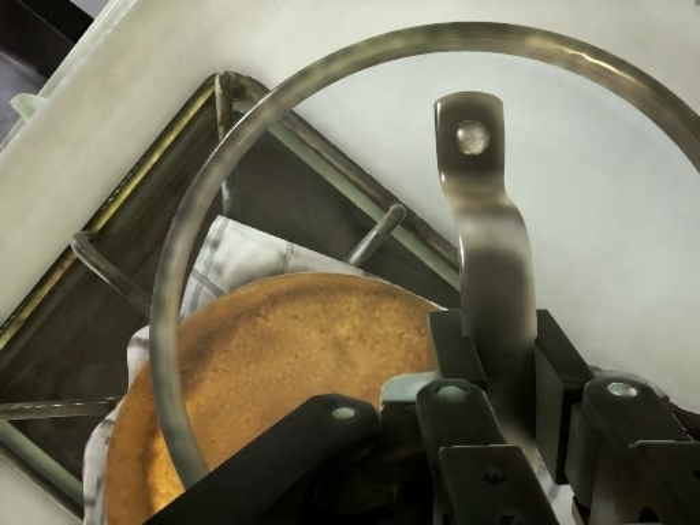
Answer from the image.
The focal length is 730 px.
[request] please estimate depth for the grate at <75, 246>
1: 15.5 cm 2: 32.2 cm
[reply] 2
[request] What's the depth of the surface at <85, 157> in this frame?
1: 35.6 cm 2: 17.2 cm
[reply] 1
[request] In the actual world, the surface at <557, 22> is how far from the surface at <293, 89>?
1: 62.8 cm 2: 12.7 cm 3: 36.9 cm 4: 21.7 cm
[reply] 4
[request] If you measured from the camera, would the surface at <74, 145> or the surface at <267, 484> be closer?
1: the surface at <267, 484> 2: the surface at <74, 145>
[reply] 1
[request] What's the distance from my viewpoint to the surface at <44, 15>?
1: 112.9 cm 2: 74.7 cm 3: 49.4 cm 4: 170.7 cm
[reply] 1
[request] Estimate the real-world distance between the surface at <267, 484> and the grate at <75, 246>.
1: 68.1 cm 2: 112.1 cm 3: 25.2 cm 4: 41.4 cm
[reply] 3
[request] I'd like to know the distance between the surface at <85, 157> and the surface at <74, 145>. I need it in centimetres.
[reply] 0.8 cm
